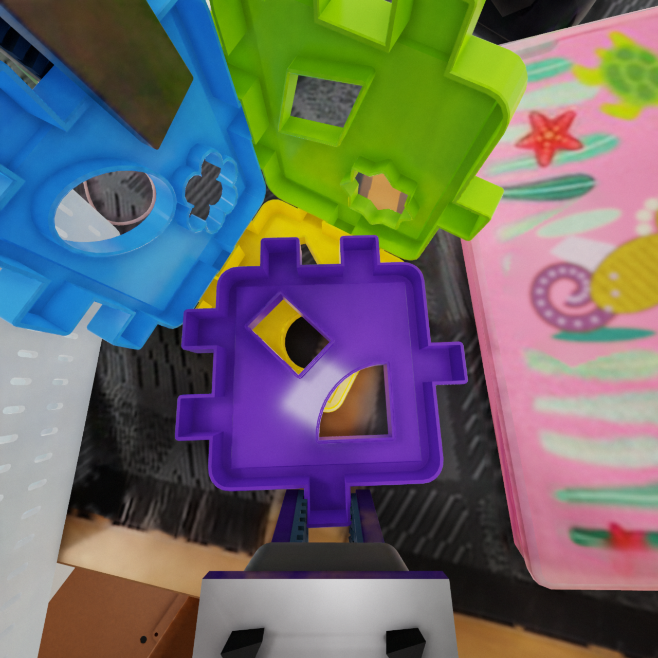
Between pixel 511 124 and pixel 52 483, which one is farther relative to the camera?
pixel 511 124

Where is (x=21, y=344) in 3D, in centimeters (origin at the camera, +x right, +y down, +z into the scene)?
(-13.0, 0.7, 12.2)

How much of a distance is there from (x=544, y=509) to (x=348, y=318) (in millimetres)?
122

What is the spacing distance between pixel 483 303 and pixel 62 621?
892 mm

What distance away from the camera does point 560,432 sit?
132 millimetres

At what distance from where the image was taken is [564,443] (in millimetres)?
131

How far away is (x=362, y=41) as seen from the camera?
0.244 feet

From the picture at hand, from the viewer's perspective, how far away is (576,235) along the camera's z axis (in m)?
0.146

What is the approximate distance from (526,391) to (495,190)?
9.3 cm

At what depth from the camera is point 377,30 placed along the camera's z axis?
7.3 centimetres

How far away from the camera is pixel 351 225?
0.180 m

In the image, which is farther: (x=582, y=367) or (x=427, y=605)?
(x=582, y=367)

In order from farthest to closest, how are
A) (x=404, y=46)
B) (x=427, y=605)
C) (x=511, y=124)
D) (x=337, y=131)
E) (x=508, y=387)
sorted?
(x=511, y=124) > (x=508, y=387) > (x=337, y=131) > (x=404, y=46) > (x=427, y=605)

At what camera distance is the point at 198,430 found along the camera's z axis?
129 millimetres

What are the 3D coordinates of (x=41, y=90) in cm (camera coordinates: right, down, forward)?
(-7.0, -5.8, 7.0)

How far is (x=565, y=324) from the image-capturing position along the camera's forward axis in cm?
14.0

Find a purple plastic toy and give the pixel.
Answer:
(251, 435)

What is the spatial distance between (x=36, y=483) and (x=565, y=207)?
1.015 feet
